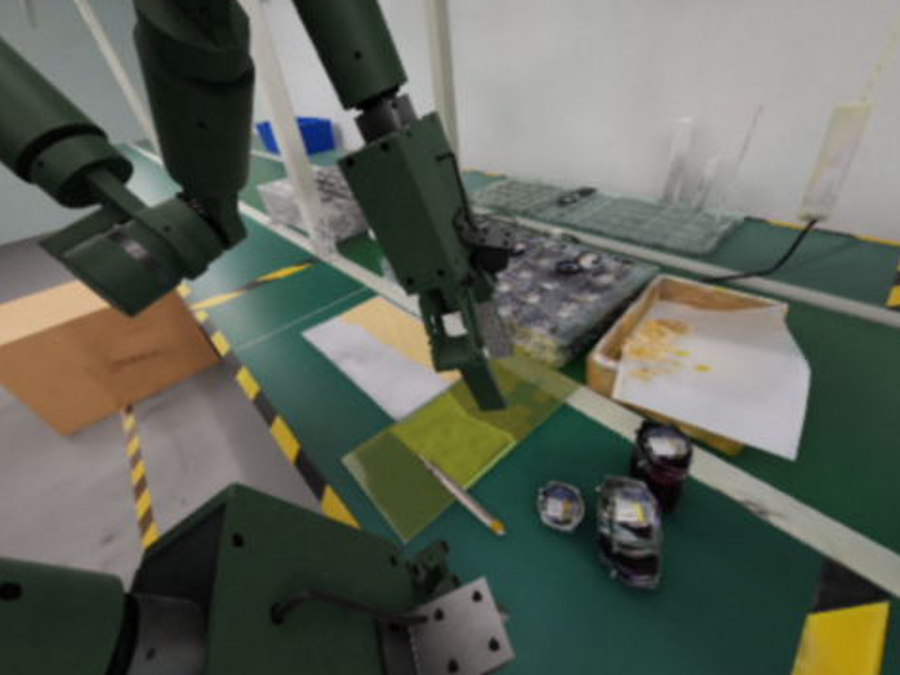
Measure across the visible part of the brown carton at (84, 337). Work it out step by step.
Actual size ≈ 62.2 cm
Endpoints: (59, 285), (119, 410)
Size in pixels = √((119 − 59)² + (410 − 285)²) = 139 px
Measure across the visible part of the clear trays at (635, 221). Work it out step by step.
Actual size ≈ 45.7 cm
Endpoints: (538, 205), (726, 236)
Size in pixels = √((726 − 538)² + (236 − 205)²) = 191 px
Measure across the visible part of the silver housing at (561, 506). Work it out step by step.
Actual size ≈ 4.4 cm
Endpoints: (538, 501), (583, 512)
Size in pixels = √((583 − 538)² + (512 − 501)²) = 46 px
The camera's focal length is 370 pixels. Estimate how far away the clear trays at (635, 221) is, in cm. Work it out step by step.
Depth = focal length × actual size ÷ size in pixels = 370 × 45.7 ÷ 191 = 88.5 cm
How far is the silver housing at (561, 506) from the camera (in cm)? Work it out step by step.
Depth = focal length × actual size ÷ size in pixels = 370 × 4.4 ÷ 46 = 35.4 cm
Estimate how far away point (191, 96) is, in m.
0.223
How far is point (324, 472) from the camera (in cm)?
43.7
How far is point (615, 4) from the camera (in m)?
0.901
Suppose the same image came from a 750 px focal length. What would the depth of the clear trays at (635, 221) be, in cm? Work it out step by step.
Depth = focal length × actual size ÷ size in pixels = 750 × 45.7 ÷ 191 = 179.5 cm
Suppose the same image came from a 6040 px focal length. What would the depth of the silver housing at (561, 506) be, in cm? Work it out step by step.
Depth = focal length × actual size ÷ size in pixels = 6040 × 4.4 ÷ 46 = 577.7 cm
